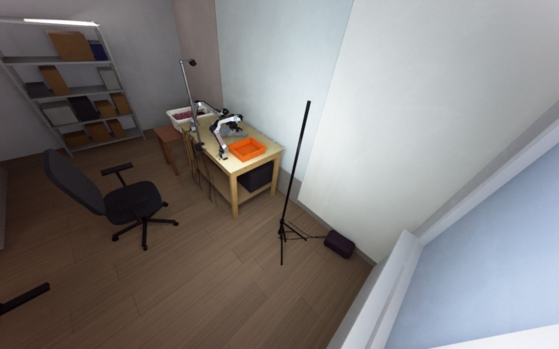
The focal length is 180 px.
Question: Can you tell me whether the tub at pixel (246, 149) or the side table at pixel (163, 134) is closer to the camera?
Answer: the tub

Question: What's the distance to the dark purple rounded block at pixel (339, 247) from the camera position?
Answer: 2.10 m

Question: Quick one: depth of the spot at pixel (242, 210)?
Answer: 2.50 m

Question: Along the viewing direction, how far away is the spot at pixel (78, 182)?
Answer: 1.49 m

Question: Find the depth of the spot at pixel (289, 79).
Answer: 1.93 m

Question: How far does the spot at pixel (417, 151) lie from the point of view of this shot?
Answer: 1.36 m

